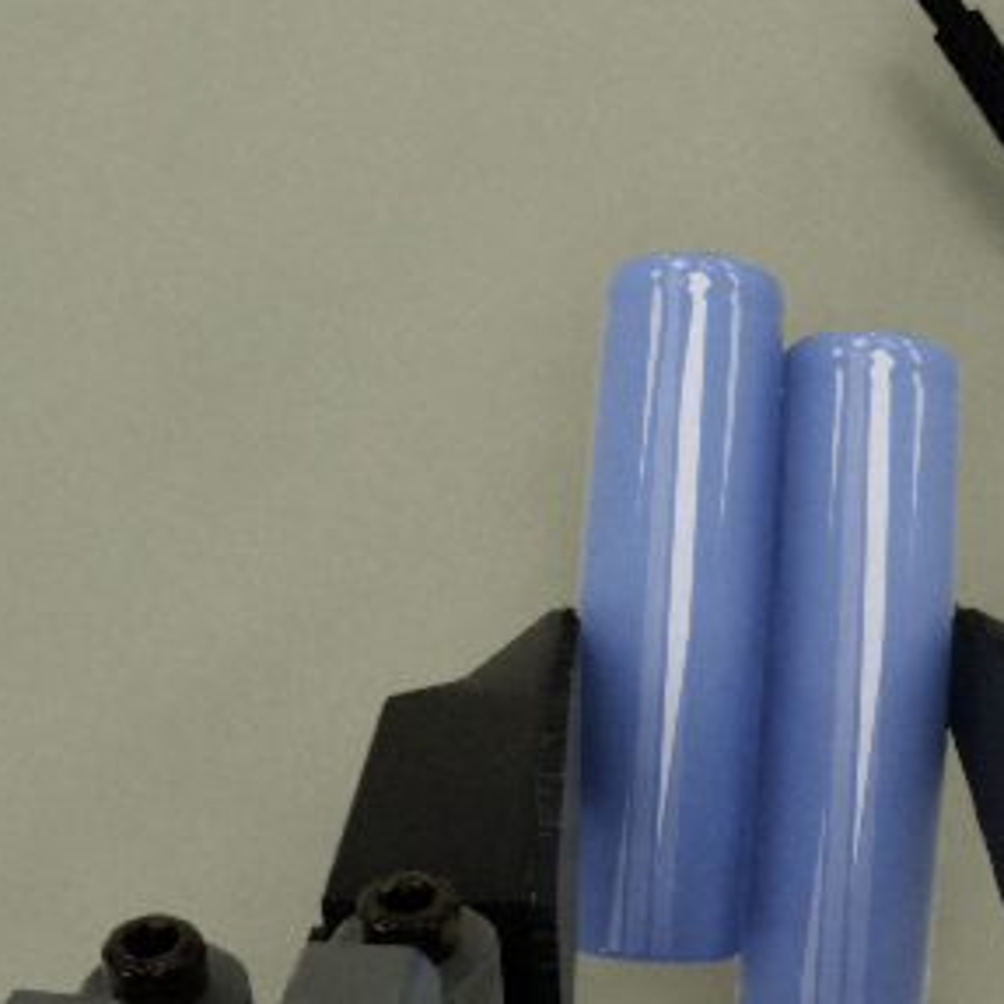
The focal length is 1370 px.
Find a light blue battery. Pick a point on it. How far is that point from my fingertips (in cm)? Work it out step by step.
Where the fingertips would meet: pixel (754, 634), depth ≈ 13.5 cm
Light blue battery: pixel (676, 477), depth ≈ 12.1 cm
Forward = object depth − fingertip depth = 12.1 − 13.5 = -1.4 cm
Right of the fingertips ≈ -0.8 cm
Down from the fingertips ≈ -1.4 cm
Straight-line distance = √(forward² + right² + down²) = √((-1.4)² + (-0.8)² + (-1.4)²) = 2.1 cm
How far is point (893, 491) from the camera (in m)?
0.122
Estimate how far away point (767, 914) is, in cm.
12.0
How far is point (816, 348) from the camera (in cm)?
12.6
